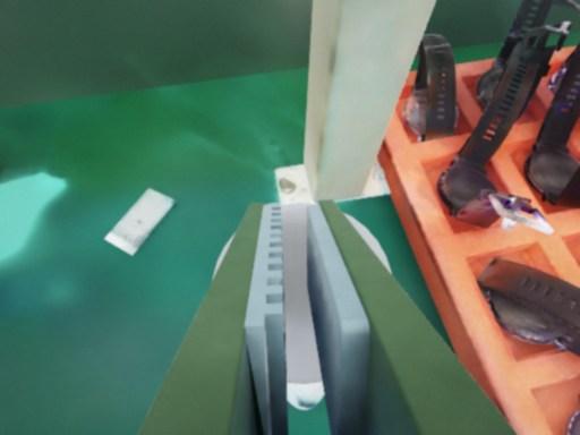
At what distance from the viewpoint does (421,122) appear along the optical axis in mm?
262

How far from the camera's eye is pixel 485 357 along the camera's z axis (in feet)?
0.597

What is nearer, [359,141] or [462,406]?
[462,406]

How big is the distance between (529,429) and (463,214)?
11.7 centimetres

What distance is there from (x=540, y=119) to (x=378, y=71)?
0.696ft

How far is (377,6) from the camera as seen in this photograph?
122 millimetres

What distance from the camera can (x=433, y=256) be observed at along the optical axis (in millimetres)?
210

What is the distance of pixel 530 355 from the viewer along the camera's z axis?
196 mm

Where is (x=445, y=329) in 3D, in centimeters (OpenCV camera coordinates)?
(10.2, 7.3, 21.3)

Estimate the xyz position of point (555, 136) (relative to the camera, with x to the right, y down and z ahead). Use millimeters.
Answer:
(204, -62, 249)

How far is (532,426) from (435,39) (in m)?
0.266

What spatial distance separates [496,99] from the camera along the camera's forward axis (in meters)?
0.225

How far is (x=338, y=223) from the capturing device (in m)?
0.061

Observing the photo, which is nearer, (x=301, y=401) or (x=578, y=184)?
(x=301, y=401)

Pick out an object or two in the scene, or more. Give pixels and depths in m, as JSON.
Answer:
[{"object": "small white rectangle", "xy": [147, 215], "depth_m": 0.248}]

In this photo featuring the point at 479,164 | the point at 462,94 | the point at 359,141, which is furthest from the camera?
the point at 462,94

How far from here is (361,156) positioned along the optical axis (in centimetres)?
20.7

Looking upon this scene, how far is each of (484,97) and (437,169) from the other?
8.1cm
